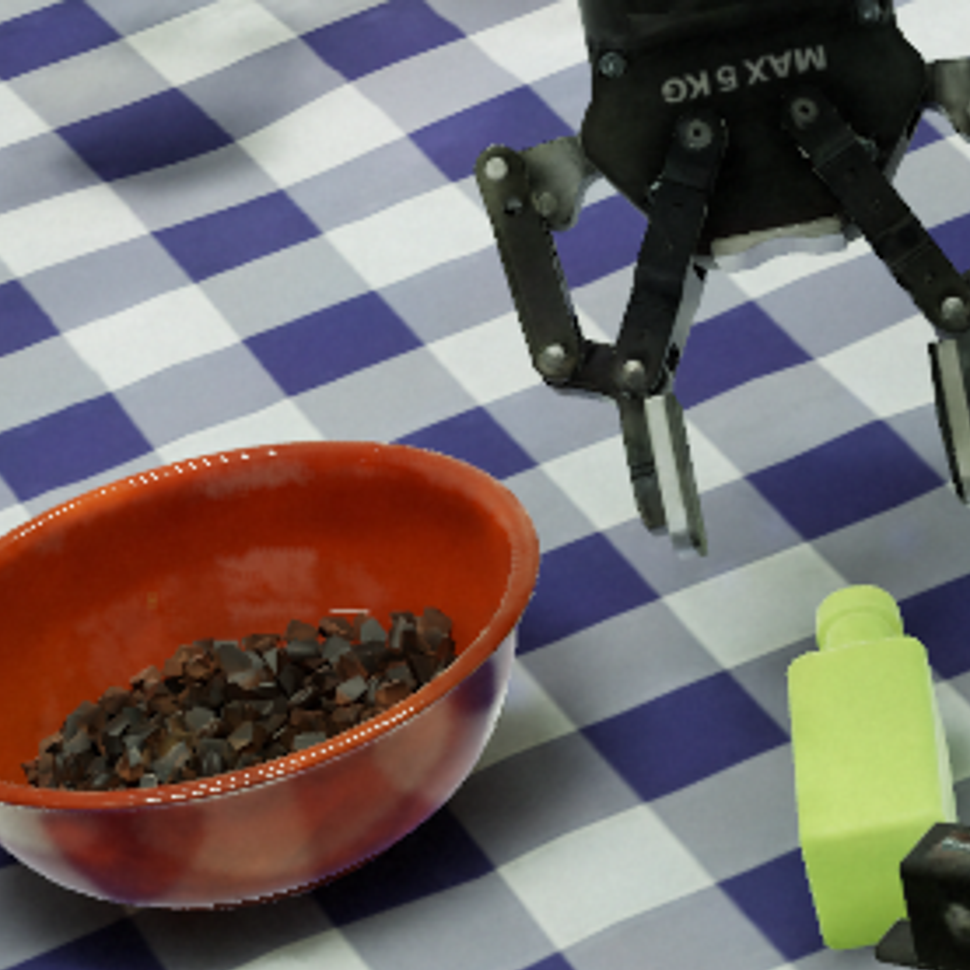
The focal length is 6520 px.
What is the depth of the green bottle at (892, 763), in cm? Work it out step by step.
True size ≈ 3.6 cm
Edge pixels: (795, 771), (948, 759)
Size in the image = √((948 - 795)² + (771 - 759)²) = 153 px
Distance from the camera = focal length × true size / size in the image = 6520 × 3.6 / 153 = 153.4 cm
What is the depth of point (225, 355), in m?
1.816
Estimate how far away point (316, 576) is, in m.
1.645
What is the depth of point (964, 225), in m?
1.791
